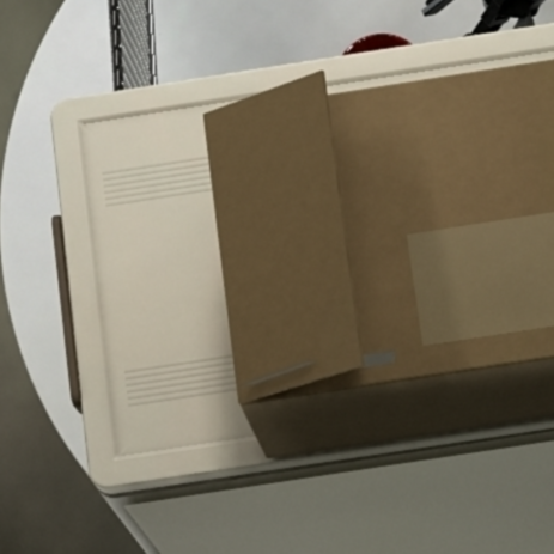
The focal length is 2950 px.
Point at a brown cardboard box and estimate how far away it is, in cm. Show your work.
Position in the image: (333, 239)
Opposite edges: (384, 84), (436, 432)
Size in pixels = sqrt((436 - 384)^2 + (432 - 84)^2) = 352 px
Actual size ≈ 25.1 cm
Depth = focal length * actual size / size in pixels = 2950 * 25.1 / 352 = 210.4 cm
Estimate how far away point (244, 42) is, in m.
3.098
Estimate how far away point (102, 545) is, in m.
3.699
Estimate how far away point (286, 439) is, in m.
2.064
